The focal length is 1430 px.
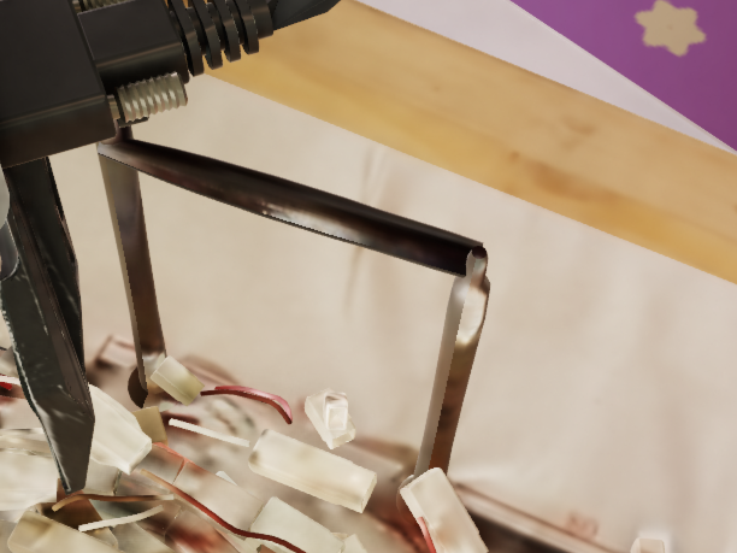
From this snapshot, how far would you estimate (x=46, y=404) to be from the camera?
0.26 meters

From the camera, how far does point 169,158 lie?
0.32 m

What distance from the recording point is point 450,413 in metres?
0.36

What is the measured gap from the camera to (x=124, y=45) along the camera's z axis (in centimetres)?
17.5

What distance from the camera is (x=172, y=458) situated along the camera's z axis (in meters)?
0.40

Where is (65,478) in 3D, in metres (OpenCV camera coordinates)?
(-0.057, 0.038, 0.273)

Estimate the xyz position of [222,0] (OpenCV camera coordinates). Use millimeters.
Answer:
(-18, -34, 180)

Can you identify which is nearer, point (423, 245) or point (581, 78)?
point (423, 245)

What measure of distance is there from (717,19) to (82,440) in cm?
82.9

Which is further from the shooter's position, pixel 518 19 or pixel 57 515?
pixel 518 19

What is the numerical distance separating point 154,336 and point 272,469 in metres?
0.06

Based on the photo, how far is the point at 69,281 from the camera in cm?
25.4

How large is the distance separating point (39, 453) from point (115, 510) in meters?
0.03

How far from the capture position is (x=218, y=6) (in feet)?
0.59

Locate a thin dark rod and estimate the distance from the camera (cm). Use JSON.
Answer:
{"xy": [231, 183], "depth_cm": 31.4}

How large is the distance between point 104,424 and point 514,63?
0.779 feet

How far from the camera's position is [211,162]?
12.48 inches

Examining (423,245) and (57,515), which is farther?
(57,515)
